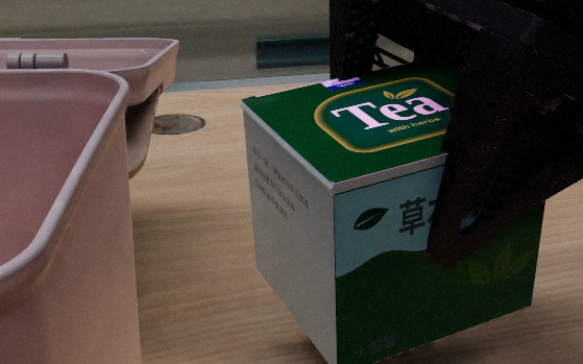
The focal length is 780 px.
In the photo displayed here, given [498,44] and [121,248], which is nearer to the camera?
[498,44]

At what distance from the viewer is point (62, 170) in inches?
11.17

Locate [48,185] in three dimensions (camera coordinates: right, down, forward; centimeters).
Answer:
(-8.9, 0.1, 28.6)

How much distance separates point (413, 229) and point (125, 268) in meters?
0.096

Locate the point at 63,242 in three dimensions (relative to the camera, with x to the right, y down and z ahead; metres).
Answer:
(-0.051, 0.014, 0.175)

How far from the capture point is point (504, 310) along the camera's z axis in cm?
28.9

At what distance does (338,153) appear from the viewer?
0.809ft

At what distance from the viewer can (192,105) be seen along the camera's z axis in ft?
2.137

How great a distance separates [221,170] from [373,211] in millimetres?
289

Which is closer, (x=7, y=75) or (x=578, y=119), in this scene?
(x=578, y=119)

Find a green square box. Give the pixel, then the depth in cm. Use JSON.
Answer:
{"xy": [353, 262], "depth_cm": 24.6}

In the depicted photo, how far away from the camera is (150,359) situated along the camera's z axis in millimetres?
327

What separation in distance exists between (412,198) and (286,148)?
0.044 metres

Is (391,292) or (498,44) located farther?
(391,292)

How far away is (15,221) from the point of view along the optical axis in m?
0.290

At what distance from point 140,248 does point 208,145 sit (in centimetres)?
16.0

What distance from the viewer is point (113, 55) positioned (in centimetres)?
43.3

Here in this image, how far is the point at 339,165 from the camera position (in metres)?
0.240
